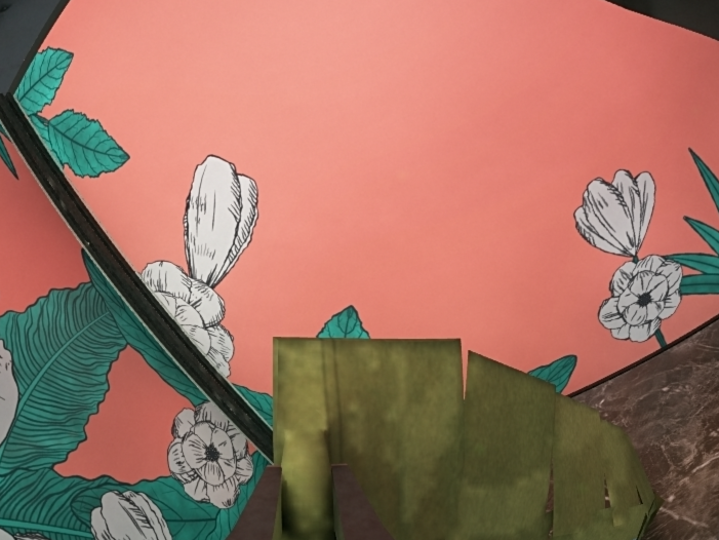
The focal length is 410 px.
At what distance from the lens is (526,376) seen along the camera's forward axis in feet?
0.592

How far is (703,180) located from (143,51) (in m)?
0.750

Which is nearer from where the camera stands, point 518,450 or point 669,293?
point 518,450

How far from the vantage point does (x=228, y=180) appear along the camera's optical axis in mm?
510

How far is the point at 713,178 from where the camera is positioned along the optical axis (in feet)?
1.295

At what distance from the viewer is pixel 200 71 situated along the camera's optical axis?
0.452m

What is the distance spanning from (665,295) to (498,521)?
0.497m

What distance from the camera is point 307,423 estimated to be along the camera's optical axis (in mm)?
101

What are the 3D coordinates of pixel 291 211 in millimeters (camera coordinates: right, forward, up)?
(-85, 516, 74)

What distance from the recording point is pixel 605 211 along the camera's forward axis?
0.447m

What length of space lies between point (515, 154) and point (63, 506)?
0.681m

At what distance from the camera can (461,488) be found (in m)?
0.138

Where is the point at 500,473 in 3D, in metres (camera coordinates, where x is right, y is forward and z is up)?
(0.061, 0.152, -0.084)

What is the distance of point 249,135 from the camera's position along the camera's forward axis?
18.92 inches

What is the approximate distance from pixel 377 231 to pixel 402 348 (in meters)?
0.378

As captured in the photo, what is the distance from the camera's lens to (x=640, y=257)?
1.506 ft

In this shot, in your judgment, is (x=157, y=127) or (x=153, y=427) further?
(x=153, y=427)

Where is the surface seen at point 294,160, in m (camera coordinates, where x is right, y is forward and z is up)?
(-0.077, 0.487, 0.133)

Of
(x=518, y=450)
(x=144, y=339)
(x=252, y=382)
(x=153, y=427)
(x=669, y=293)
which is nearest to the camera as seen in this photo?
(x=518, y=450)

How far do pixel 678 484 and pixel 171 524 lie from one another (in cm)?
65.4

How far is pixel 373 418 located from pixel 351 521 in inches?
2.09

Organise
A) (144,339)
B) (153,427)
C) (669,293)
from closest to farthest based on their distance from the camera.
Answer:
(669,293), (153,427), (144,339)

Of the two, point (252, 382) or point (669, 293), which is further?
point (252, 382)
